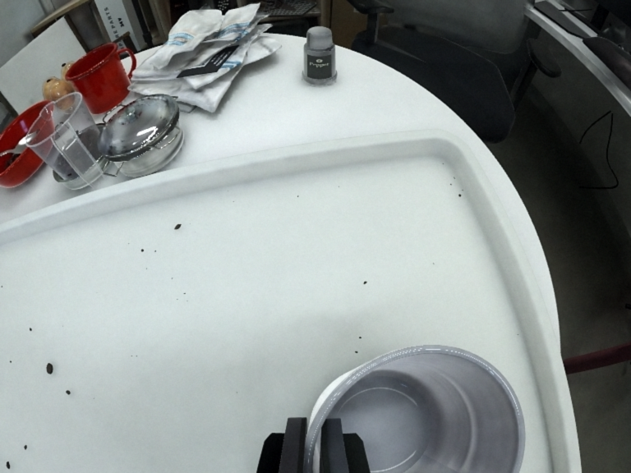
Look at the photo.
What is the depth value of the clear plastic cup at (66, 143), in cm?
20.9 cm
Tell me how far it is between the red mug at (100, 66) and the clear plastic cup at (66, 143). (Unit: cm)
16.7 cm
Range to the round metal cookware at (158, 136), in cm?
25.7 cm
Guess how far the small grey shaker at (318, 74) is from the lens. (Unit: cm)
32.8 cm
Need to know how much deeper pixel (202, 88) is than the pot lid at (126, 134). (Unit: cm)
7.5 cm
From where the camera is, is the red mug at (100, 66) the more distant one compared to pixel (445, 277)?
yes
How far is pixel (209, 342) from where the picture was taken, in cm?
19.8 cm
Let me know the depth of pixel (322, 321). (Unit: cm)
20.6 cm
